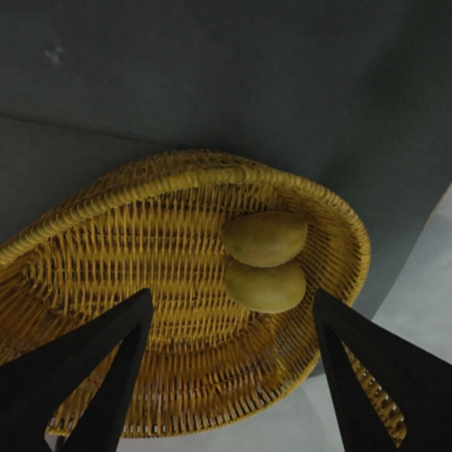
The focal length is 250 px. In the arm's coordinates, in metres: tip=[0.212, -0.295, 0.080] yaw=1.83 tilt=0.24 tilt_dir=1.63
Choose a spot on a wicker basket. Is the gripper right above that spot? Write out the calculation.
Wicker basket: pixel (3, 318)
Spot straight below the gripper: (205, 207)
Offset right in the picture ≈ -0.144 m
Offset up in the picture ≈ -0.059 m
Picture right, in the arm's axes = (cos(yaw), sin(yaw)) = (cos(1.83), sin(1.83)) = (-0.256, 0.967)
Picture up, in the arm's axes = (-sin(yaw), cos(yaw)) = (-0.967, -0.256)
Move = offset right * picture right + offset up * picture up = -0.144 * (-0.256, 0.967) + (-0.059) * (-0.967, -0.256) = (0.094, -0.124) m
Target = tip + move = (0.212, -0.295) + (0.094, -0.124) = (0.306, -0.419) m
Length of the move = sqrt(0.094^2 + (-0.124)^2) = 0.156 m
Lined up (within 0.02 m)? 0.156 >= 0.02, so no
